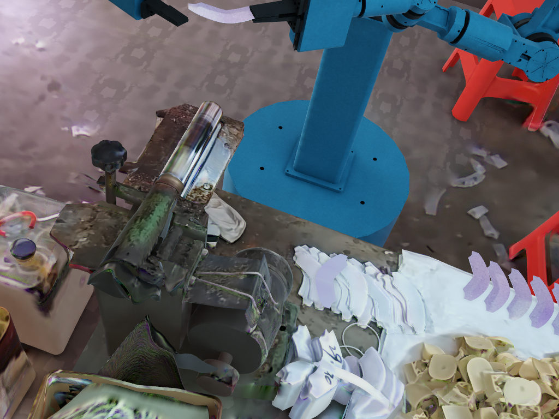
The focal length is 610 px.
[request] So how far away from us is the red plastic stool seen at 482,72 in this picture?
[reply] The red plastic stool seen at 482,72 has a depth from the camera of 233.8 cm.
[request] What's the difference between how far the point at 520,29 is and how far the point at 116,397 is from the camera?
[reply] In this image, the point at 520,29 is behind the point at 116,397 by roughly 42.0 cm.
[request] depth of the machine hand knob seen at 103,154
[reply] From the lens, the machine hand knob seen at 103,154 is about 77.2 cm away.
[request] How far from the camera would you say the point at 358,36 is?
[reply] The point at 358,36 sits 139.7 cm from the camera.
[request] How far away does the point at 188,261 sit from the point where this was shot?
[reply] Relative to the camera, the point at 188,261 sits at a depth of 80.1 cm.
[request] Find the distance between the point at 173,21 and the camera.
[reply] Measured from the camera, the point at 173,21 is 94.5 cm away.
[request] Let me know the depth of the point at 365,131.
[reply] In this image, the depth of the point at 365,131 is roughly 195.6 cm.
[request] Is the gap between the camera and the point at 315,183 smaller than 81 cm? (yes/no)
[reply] no
